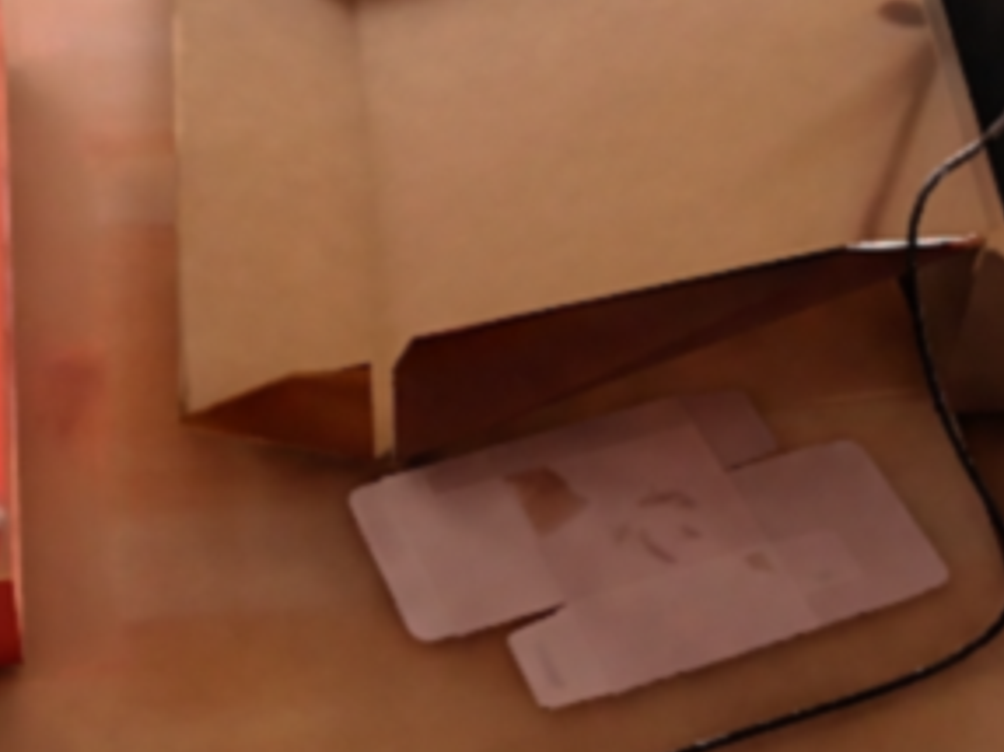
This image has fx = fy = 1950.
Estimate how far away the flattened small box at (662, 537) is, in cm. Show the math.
Physical size ≈ 19.4 cm
Edges: (402, 613), (880, 475)
Size in pixels = sqrt((880 - 402)^2 + (613 - 475)^2) = 498 px
Distance from the camera = focal length * physical size / size in pixels = 1950 * 19.4 / 498 = 76.0 cm
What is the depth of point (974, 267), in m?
0.726
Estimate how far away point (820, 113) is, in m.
0.784
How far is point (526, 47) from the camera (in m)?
0.869
